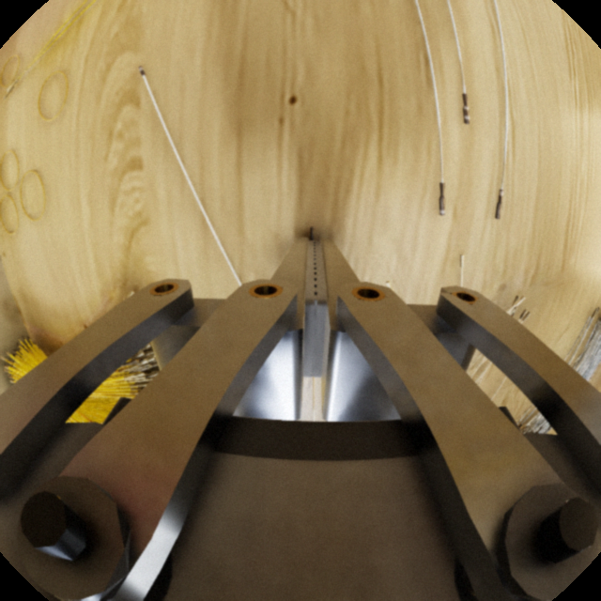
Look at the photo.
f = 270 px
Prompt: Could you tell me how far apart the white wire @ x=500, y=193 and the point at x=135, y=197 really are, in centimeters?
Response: roughly 15.9 centimeters

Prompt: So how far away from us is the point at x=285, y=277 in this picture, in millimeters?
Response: roughly 65 millimeters

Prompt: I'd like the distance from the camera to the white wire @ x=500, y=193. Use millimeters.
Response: roughly 88 millimeters

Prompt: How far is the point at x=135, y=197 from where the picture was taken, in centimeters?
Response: roughly 9.7 centimeters

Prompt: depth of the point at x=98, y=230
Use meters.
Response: roughly 0.104 meters

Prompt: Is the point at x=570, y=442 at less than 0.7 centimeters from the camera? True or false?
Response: false

